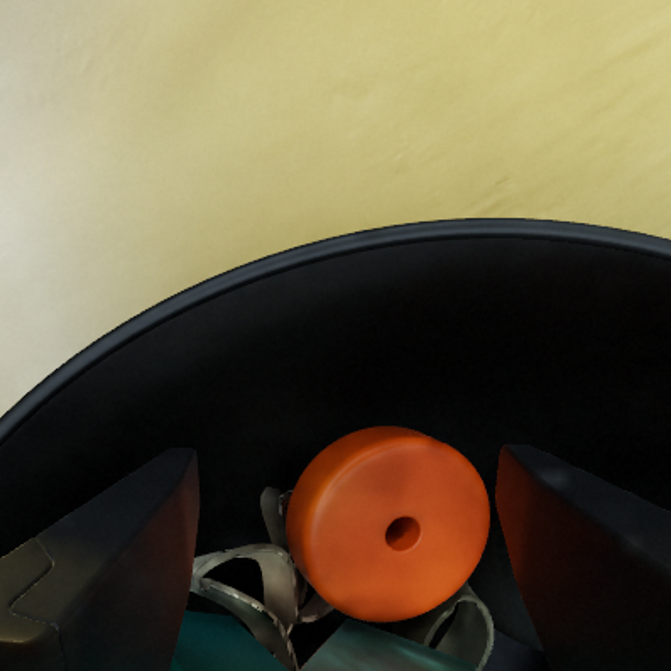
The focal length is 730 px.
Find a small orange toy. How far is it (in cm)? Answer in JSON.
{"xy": [409, 511], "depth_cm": 13.2}
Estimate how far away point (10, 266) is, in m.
0.153
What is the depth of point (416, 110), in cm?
15.1
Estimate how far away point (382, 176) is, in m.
0.152
